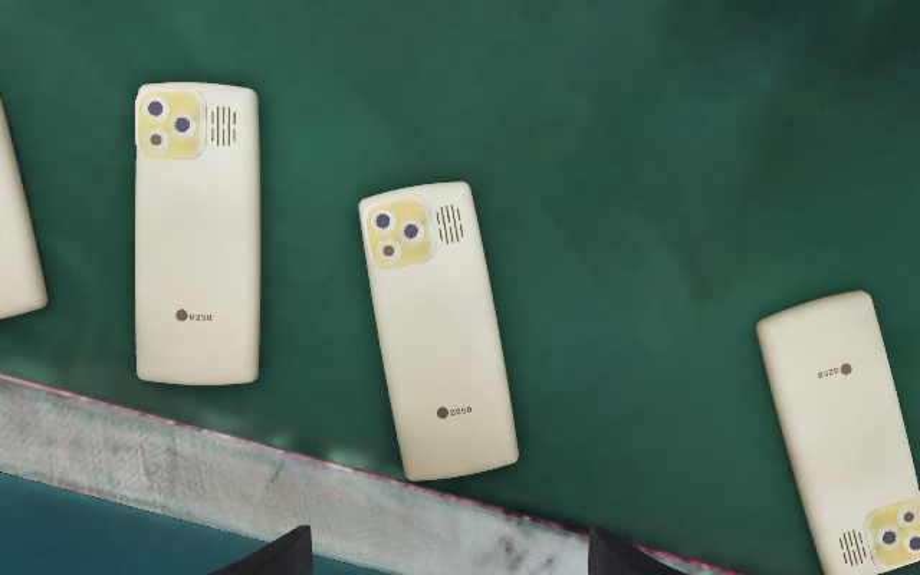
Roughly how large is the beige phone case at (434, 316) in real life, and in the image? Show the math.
Real span ≈ 13.3 cm
Edge pixels: (412, 187), (463, 475)
Span in the image = √((463 − 412)² + (475 − 187)²) = 292 px
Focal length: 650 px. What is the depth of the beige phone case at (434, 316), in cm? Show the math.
Distance from the camera = focal length × real span / span in the image = 650 × 13.3 / 292 = 29.6 cm
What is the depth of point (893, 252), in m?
0.305
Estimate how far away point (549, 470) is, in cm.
30.8
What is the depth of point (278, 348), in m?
0.301
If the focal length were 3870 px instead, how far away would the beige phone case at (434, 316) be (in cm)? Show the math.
Distance from the camera = focal length × real span / span in the image = 3870 × 13.3 / 292 = 176.3 cm
